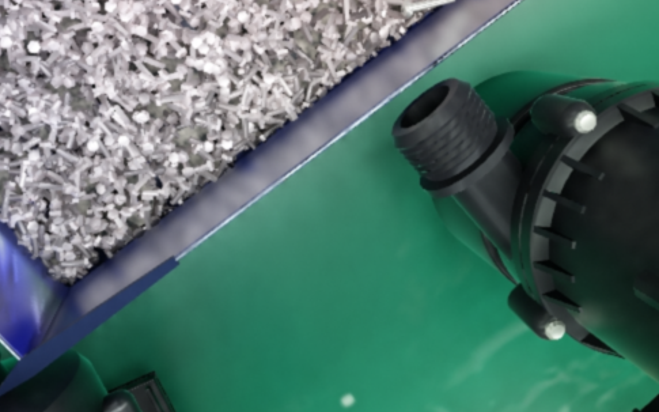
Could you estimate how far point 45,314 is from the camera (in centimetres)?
22.7

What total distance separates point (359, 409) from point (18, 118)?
0.561 ft

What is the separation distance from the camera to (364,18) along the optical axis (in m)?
0.242

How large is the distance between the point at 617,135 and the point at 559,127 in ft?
0.047

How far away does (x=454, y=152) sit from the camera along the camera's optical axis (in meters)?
0.185

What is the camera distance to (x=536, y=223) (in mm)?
182

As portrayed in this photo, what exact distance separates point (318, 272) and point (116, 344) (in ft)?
0.266

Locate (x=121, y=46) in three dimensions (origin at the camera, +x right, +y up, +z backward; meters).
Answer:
(-0.067, 0.051, -0.227)

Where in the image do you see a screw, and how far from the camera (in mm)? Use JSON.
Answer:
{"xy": [425, 4], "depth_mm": 236}

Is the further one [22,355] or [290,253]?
[290,253]

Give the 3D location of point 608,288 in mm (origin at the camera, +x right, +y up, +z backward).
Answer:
(63, -19, -158)

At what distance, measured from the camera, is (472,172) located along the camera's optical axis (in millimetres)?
185

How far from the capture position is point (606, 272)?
0.517 feet

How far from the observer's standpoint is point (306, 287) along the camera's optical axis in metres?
0.274

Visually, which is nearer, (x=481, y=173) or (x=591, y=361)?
(x=481, y=173)

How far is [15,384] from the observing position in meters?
0.200

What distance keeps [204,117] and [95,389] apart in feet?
0.306

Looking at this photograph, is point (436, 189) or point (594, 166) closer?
point (594, 166)
